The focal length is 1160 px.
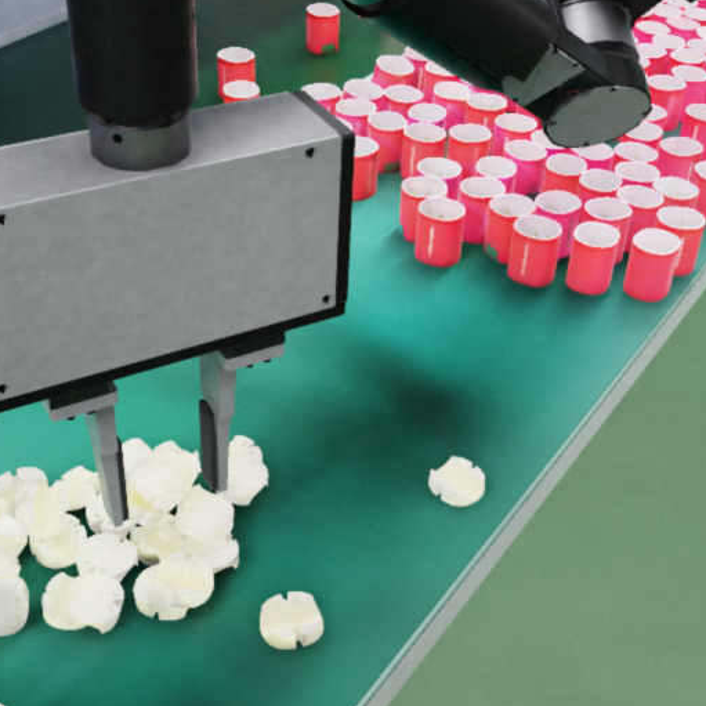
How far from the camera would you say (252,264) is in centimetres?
44.4

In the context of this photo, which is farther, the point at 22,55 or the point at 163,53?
the point at 22,55

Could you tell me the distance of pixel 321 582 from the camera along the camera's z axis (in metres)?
0.539

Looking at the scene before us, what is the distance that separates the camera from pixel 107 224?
1.319 feet

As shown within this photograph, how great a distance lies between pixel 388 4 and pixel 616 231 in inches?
11.66

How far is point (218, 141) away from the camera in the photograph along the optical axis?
1.390 feet

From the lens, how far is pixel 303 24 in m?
1.099

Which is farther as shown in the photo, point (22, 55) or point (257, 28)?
point (257, 28)

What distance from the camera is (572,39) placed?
576mm

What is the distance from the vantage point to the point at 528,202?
761 millimetres

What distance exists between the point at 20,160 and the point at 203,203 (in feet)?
0.215

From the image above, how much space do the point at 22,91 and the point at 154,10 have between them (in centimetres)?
63.7

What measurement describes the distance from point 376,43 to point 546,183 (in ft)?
1.093

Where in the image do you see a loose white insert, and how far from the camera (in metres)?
(205,509), 0.551 metres

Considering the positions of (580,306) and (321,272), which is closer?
(321,272)

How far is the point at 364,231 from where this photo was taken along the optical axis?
79.0cm

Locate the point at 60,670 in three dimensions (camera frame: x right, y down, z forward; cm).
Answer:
(-12.5, 13.5, 49.4)

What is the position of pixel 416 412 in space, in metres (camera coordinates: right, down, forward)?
(0.035, 0.032, 0.639)
